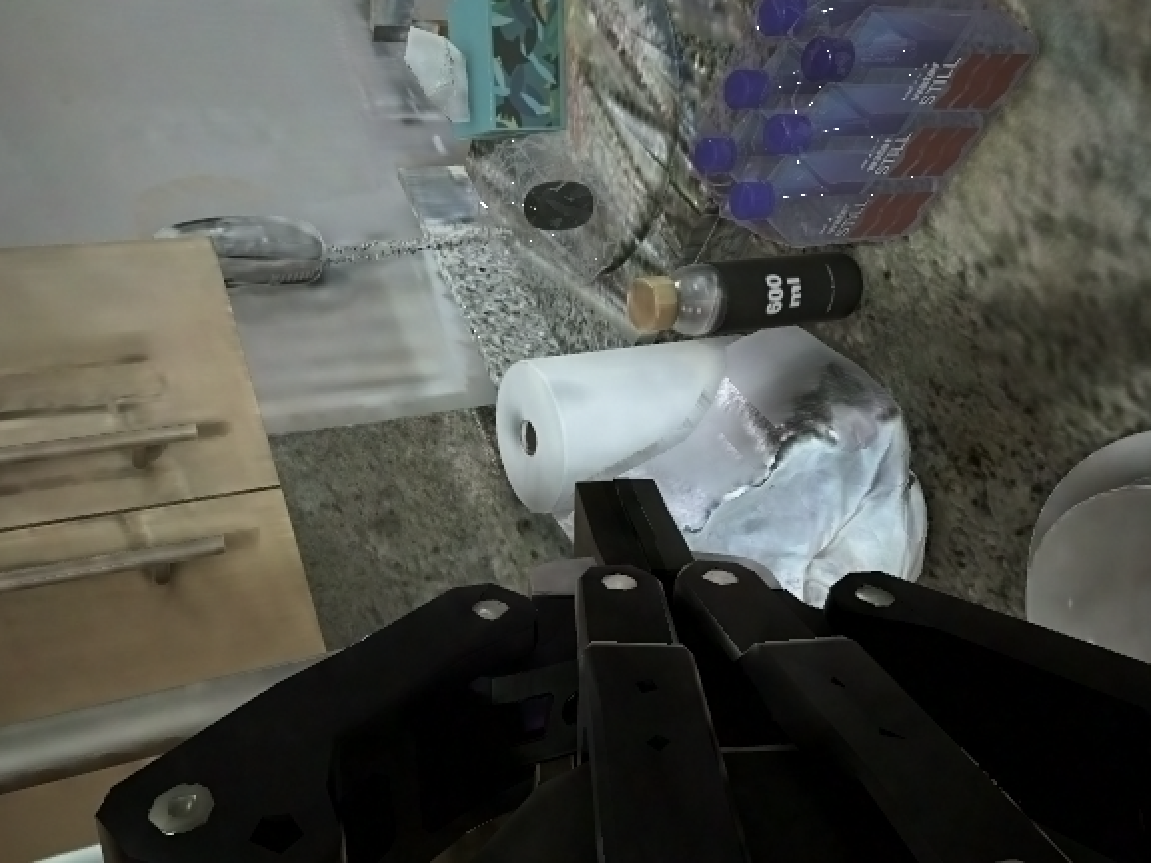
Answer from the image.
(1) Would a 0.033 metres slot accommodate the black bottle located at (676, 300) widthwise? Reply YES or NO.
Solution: NO.
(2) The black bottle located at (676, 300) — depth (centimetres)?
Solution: I'd estimate 82 centimetres.
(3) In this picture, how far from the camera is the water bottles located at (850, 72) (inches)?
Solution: About 26 inches.
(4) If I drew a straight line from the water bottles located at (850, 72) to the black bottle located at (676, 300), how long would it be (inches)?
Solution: roughly 9 inches
